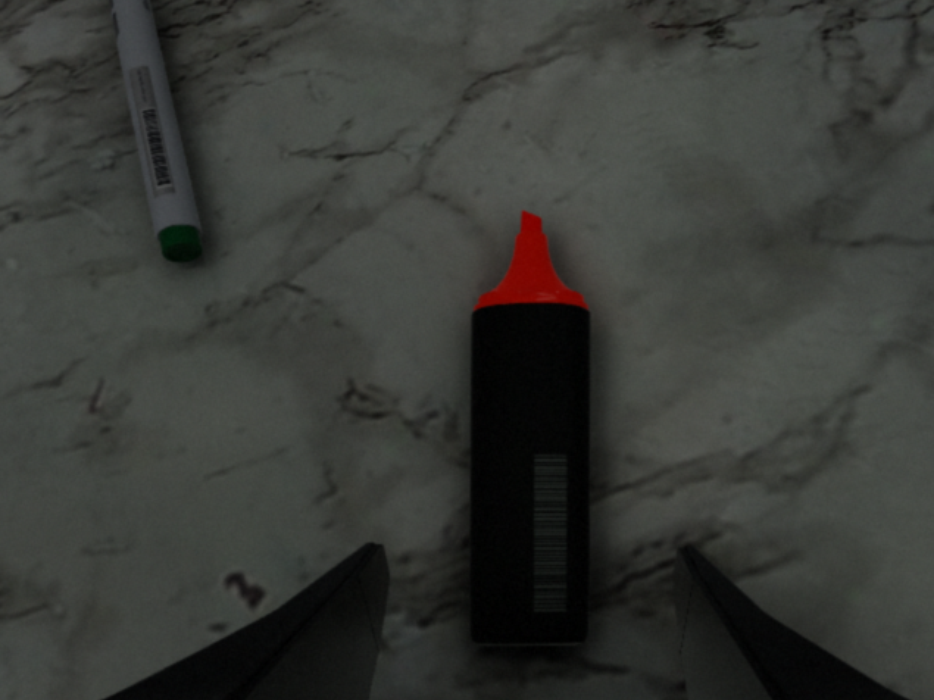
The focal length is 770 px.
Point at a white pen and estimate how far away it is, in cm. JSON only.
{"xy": [144, 50], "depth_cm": 20.4}
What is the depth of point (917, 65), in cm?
20.7
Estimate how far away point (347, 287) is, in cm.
19.0
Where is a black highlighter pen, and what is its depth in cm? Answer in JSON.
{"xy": [544, 591], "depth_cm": 15.1}
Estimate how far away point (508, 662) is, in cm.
15.8
